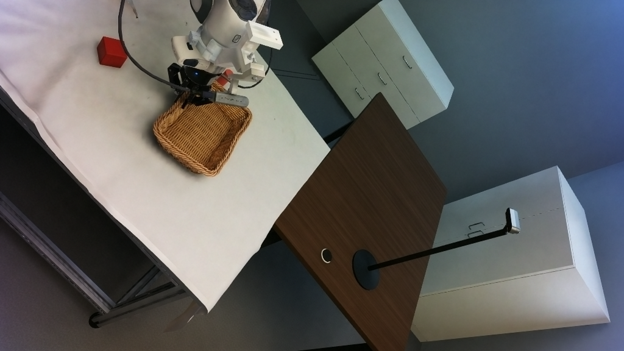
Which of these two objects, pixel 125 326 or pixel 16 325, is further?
pixel 125 326

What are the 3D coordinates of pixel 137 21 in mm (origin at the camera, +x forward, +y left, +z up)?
(1061, 492, 435)

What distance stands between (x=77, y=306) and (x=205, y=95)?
1066mm

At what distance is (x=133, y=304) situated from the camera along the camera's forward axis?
1103 mm

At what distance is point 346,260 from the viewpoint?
53.07 inches

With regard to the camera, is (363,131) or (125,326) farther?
(363,131)

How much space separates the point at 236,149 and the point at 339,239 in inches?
19.83

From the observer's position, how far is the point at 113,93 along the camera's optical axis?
0.93 m

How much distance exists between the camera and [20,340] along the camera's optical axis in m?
1.21

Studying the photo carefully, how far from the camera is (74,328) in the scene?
131.7cm

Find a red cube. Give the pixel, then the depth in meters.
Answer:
(114, 50), 0.917 meters

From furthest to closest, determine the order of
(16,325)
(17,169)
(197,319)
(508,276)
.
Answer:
1. (508,276)
2. (197,319)
3. (17,169)
4. (16,325)

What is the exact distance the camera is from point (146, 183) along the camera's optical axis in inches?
35.50

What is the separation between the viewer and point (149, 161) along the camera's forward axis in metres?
0.93

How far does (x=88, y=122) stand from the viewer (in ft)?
2.82

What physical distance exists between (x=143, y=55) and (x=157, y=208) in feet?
1.44

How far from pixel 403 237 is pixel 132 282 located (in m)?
1.15

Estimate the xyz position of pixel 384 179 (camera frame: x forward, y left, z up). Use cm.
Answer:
(174.9, -33.5, -1.8)
